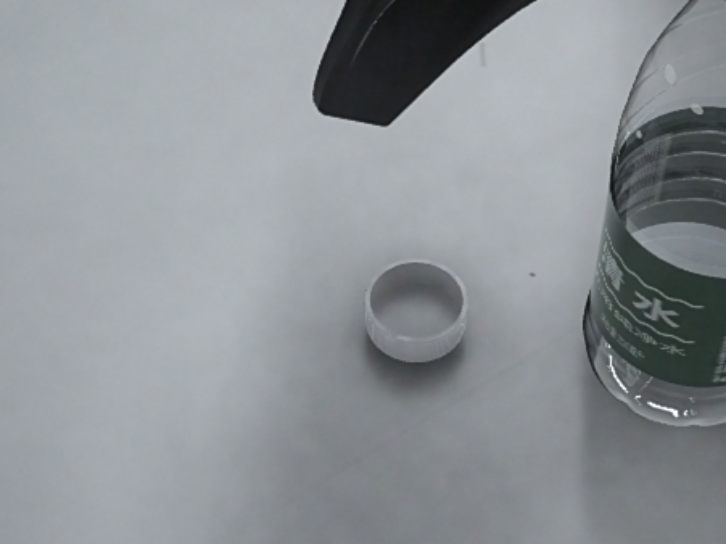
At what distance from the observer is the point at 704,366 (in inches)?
19.95

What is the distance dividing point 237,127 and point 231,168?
0.058 feet

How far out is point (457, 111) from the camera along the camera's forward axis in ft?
2.020

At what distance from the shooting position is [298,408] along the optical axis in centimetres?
54.4

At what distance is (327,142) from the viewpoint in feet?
1.993

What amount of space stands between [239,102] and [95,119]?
48 millimetres

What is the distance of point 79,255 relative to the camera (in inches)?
22.79

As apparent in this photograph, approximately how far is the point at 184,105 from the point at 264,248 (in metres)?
0.068

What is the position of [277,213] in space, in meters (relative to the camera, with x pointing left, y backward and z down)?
(0.028, -0.589, -0.019)

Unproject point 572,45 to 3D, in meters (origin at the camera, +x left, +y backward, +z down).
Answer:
(-0.073, -0.634, -0.079)

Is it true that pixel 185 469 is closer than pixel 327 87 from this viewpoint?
No

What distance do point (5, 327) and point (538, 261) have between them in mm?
168

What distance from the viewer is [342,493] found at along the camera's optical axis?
52.7 cm

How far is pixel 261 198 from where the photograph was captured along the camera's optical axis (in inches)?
23.34

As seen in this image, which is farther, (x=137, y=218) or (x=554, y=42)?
(x=554, y=42)

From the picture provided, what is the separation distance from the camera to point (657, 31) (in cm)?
63.8

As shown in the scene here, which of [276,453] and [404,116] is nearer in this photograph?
[276,453]

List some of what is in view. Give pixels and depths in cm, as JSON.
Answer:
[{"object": "white bottle cap", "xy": [396, 311], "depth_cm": 56.3}]
